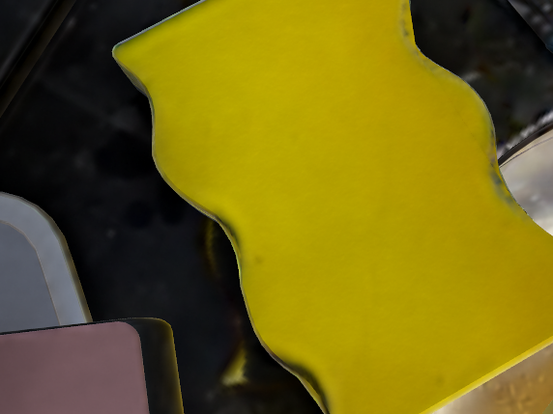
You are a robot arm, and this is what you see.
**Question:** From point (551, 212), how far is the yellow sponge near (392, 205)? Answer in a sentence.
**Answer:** Measured in 3D, the distance from point (551, 212) to the yellow sponge near (392, 205) is 18.8 cm.

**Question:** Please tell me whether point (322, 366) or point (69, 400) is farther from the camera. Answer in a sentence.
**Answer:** Between point (69, 400) and point (322, 366), the one that lies farther from the camera is point (322, 366).

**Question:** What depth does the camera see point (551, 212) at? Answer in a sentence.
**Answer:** The estimated depth of point (551, 212) from the camera is 32.3 cm.

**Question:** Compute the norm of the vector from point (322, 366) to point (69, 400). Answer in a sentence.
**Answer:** A straight line from point (322, 366) to point (69, 400) would be 7.4 cm long.

